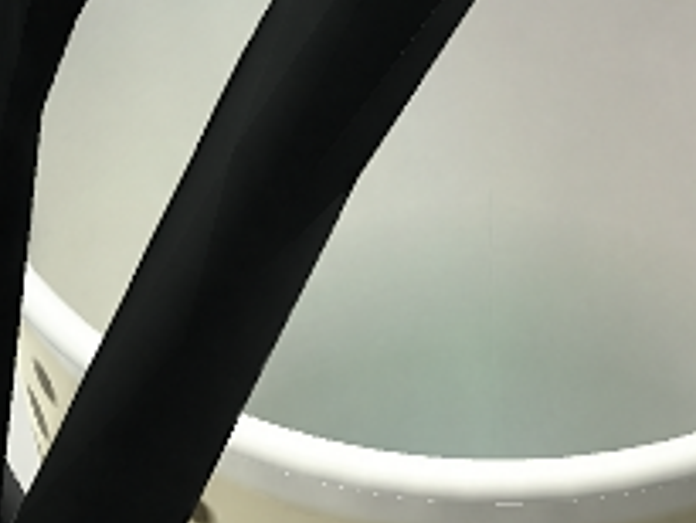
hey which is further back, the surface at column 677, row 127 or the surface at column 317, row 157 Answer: The surface at column 677, row 127 is more distant.
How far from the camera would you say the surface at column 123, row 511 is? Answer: About 0.194 metres from the camera.
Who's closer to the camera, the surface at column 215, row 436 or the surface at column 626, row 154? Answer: The surface at column 215, row 436, I think.
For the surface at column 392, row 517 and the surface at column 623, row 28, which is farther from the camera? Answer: The more distant is the surface at column 623, row 28.
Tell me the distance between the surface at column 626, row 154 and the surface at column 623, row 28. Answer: Approximately 0.013 metres.
